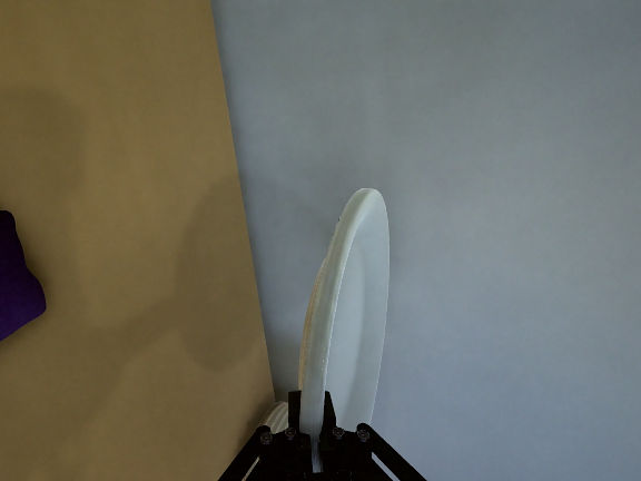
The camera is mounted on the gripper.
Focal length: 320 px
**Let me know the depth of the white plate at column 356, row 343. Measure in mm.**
About 273 millimeters.

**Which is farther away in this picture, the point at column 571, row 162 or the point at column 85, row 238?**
The point at column 571, row 162.

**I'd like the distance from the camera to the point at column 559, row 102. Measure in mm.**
About 268 millimeters.

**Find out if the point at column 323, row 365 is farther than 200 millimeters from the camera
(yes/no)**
No.

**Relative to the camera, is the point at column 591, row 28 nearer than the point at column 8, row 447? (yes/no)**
No.

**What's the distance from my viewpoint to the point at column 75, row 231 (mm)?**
About 170 millimeters.

